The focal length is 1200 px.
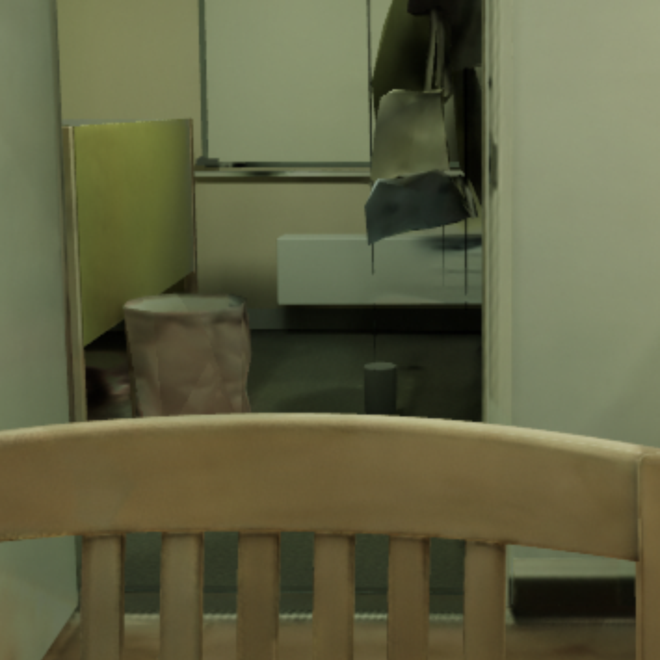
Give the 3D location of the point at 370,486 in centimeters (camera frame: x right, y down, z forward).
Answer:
(2.5, 9.2, 72.2)

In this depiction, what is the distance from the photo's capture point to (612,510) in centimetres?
67.9

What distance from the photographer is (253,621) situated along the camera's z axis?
2.428 ft

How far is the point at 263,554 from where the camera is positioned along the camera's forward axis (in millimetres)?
739

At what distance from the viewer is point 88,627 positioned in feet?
2.450

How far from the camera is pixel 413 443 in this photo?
71.5 cm

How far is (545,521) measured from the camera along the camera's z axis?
69.3 cm

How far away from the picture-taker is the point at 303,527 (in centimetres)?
73.0

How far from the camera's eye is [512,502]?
0.699 m

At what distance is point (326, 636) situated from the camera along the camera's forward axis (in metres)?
0.733

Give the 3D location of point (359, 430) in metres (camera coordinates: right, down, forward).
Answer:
(0.019, 0.059, 0.722)

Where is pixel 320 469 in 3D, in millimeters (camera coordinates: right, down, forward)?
(-4, 83, 727)
